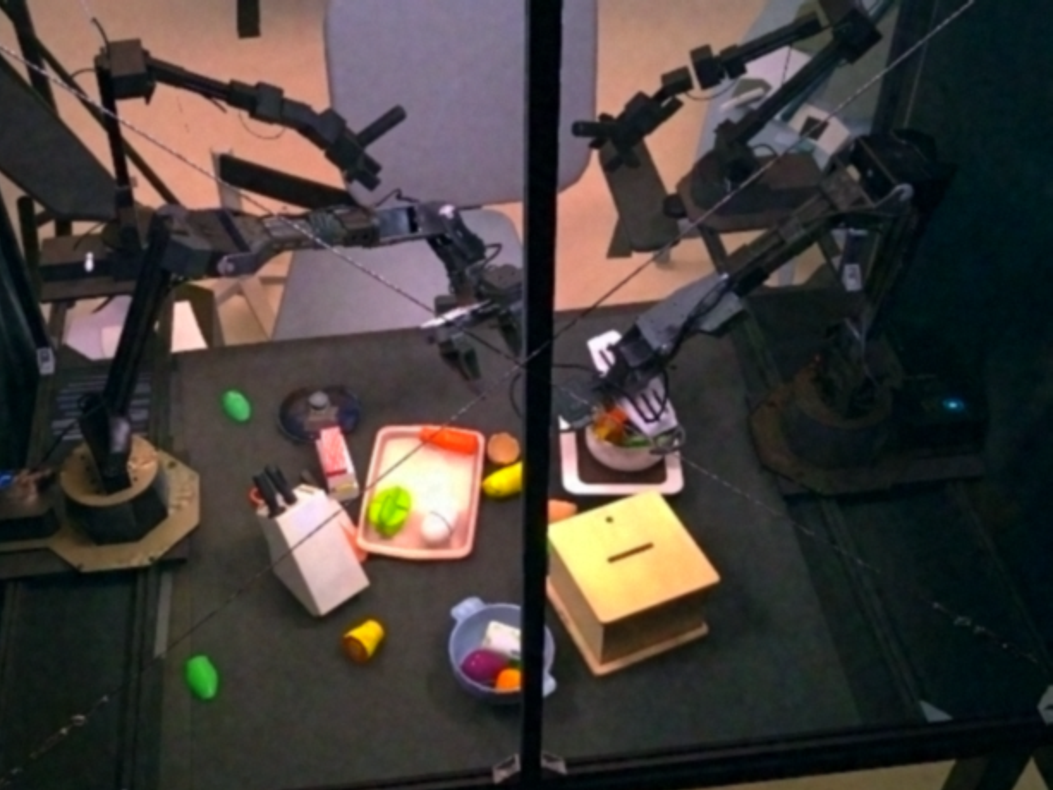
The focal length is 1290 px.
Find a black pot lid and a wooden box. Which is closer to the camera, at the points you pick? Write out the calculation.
Black pot lid: at (323, 397), depth ≈ 179.9 cm
Wooden box: at (619, 564), depth ≈ 147.3 cm
Depths: 147.3 < 179.9
Closer to the camera: wooden box
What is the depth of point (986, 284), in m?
1.608
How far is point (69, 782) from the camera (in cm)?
145.0
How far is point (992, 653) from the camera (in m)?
1.489
